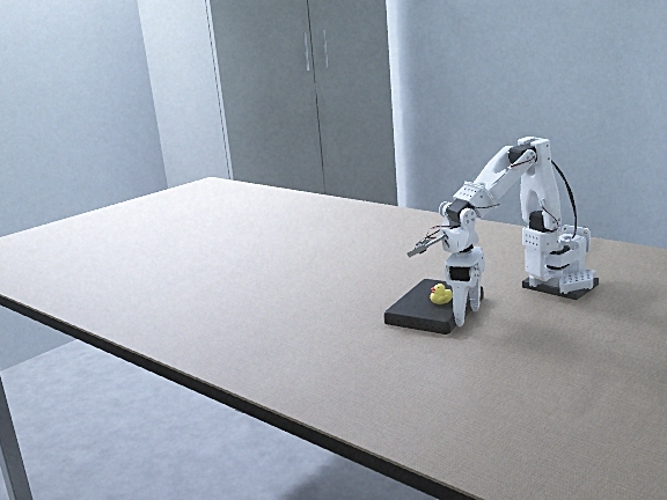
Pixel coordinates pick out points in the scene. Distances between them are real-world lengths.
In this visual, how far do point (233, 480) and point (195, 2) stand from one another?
1.590 meters

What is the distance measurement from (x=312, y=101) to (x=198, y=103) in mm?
452

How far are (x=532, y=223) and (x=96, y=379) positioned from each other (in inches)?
76.96

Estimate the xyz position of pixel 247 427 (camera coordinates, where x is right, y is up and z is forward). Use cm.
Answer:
(-26.1, -53.9, 227.9)

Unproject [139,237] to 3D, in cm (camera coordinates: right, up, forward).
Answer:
(-43.3, 2.7, 169.1)

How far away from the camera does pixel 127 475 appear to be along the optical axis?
2108 mm

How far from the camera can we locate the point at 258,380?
101.8cm

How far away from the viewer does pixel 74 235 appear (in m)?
1.751

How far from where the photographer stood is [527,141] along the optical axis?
44.28 inches

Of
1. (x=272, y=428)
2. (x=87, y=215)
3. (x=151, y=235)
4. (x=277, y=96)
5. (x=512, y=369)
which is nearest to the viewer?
(x=512, y=369)

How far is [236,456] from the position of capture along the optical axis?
2140 millimetres

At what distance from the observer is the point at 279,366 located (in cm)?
105.0

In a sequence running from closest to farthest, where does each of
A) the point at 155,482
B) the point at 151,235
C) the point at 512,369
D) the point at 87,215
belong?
1. the point at 512,369
2. the point at 151,235
3. the point at 87,215
4. the point at 155,482

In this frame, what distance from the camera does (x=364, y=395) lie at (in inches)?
37.56

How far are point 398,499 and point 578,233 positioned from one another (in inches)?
38.09

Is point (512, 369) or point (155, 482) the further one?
point (155, 482)

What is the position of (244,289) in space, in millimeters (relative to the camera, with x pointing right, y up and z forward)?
(-157, -71, 1337)

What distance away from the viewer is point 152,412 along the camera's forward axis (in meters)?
2.417

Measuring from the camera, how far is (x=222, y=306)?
1.275 metres

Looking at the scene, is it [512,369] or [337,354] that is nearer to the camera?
[512,369]

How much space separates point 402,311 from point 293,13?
1943 millimetres

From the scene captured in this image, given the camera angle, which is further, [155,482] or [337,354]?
[155,482]

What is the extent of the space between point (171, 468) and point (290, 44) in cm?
157.5
